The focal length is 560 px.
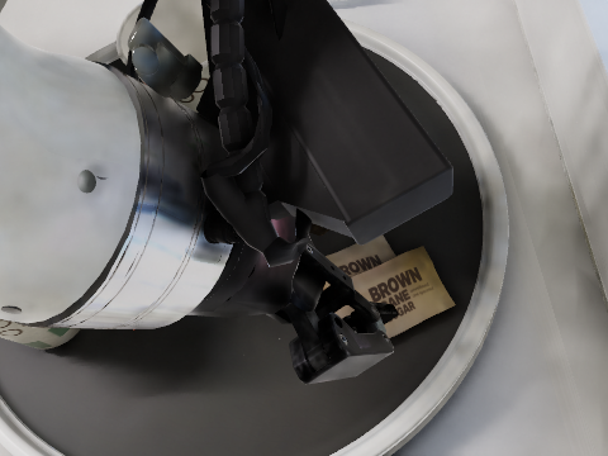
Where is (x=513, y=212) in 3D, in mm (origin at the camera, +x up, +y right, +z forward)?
(13, 169, 451)

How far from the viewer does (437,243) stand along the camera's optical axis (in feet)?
1.391

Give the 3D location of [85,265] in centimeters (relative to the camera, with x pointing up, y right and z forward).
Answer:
(-1.0, -6.0, 15.3)

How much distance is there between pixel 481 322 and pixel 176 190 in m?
0.274

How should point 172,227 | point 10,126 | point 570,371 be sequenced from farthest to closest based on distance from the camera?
point 570,371 → point 172,227 → point 10,126

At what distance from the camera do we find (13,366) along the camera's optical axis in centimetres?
41.5

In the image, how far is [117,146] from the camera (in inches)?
6.09

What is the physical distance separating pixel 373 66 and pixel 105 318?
0.119 meters

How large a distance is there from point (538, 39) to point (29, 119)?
1.577 ft

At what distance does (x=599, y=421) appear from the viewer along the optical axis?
1.218 feet

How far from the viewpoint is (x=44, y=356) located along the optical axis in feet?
1.365

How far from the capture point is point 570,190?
45.4 cm

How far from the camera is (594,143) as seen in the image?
1.331 feet

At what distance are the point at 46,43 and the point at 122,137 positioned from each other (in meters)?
0.539

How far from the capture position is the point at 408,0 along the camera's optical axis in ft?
1.901

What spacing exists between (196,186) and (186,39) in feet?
1.048

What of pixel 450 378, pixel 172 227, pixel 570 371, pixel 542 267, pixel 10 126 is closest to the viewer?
pixel 10 126

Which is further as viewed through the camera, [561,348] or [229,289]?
[561,348]

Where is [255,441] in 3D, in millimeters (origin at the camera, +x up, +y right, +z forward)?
(-142, -32, 371)

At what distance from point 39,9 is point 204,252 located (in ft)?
1.930

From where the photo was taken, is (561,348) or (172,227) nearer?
(172,227)

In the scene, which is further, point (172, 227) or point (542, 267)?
point (542, 267)

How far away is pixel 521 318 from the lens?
1.343ft
